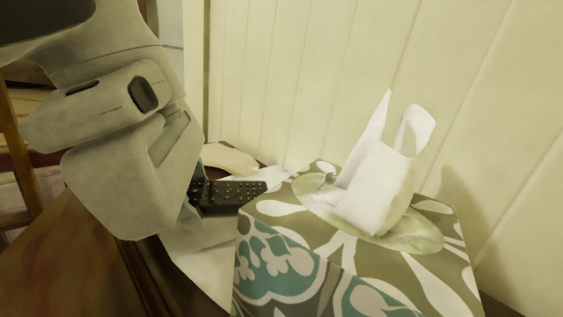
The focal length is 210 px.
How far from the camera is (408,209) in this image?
0.143 m

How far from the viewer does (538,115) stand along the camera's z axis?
214 millimetres

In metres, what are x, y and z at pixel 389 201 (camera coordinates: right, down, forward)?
(0.055, 0.022, 0.110)

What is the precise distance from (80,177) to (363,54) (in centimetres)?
34.7

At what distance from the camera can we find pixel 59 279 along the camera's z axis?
24.8cm

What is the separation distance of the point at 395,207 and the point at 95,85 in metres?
0.197

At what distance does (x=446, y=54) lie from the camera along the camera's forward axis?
0.253 meters

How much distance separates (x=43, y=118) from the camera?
12.3 centimetres

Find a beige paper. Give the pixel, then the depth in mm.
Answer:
[221,151], 503 mm

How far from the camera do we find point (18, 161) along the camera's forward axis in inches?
23.02

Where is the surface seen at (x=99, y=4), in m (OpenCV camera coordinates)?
(-0.123, -0.104, 0.146)

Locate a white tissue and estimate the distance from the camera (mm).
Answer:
(371, 201), 114 mm

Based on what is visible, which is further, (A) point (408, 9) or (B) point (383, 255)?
(A) point (408, 9)

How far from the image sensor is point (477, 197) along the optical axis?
0.259 metres

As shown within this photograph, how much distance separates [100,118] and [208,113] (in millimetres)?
540

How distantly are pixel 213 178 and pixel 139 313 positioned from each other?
0.231 m

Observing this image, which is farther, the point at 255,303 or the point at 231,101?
the point at 231,101

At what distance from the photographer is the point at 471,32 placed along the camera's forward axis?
23.6cm

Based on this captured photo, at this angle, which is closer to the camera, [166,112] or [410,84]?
[166,112]
